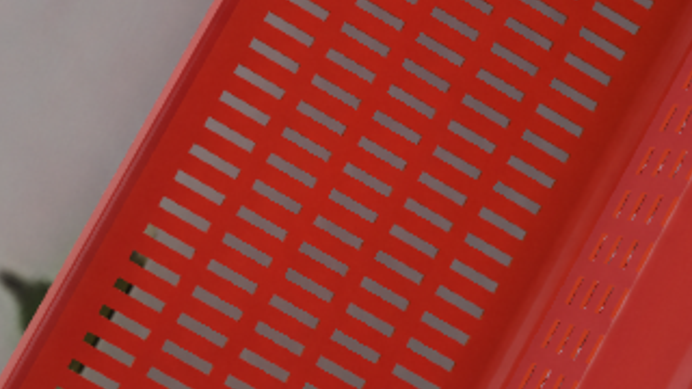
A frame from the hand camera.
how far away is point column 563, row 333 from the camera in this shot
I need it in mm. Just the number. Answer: 361
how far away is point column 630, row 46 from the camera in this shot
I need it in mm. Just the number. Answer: 384
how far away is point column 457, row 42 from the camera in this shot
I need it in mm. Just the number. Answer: 378
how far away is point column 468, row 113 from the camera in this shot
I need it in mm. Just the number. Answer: 377
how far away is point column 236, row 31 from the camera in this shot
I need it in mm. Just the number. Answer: 370
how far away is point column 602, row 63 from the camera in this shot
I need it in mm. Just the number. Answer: 383
